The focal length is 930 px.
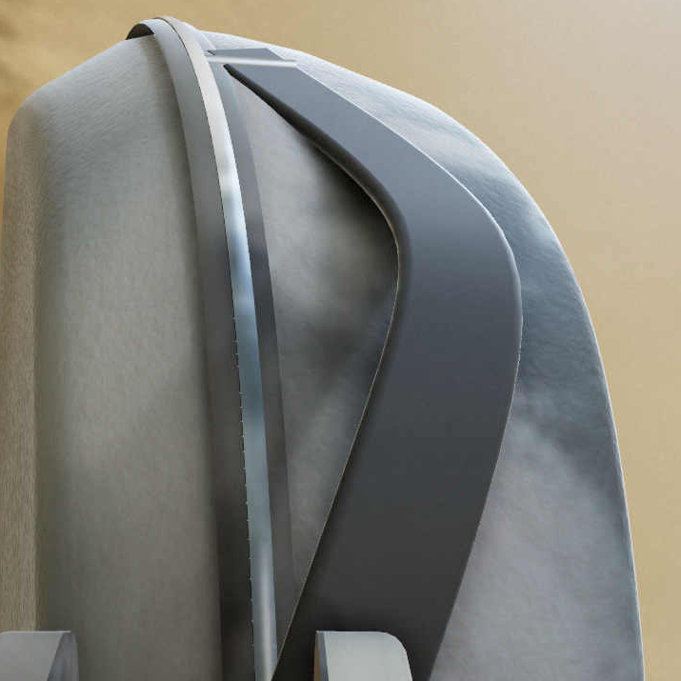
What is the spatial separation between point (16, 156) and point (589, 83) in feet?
0.730

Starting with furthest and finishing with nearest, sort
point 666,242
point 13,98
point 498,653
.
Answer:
point 13,98, point 666,242, point 498,653

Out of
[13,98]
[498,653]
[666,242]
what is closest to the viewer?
[498,653]

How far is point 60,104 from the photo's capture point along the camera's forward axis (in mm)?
180

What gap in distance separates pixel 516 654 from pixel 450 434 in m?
0.041

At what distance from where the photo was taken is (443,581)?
8.5 centimetres

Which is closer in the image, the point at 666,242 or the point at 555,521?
the point at 555,521

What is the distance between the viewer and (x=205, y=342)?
121 mm

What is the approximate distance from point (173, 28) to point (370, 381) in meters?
0.092

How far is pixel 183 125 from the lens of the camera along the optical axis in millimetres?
136

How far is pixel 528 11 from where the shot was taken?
1.165 ft

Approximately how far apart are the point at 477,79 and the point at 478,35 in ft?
0.060

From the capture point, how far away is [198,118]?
0.137 meters

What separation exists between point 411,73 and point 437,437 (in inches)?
11.06

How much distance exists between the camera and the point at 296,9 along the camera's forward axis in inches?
13.98

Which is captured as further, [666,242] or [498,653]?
[666,242]

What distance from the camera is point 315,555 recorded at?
8.3cm

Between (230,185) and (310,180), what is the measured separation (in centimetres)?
1.2

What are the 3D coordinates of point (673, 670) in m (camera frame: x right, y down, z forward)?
(0.103, 0.103, 0.303)

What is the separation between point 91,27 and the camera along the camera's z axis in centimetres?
36.0

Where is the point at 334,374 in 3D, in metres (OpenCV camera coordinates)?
(-0.001, 0.004, 0.119)

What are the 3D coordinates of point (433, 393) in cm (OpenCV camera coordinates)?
(0.9, 0.5, 9.2)
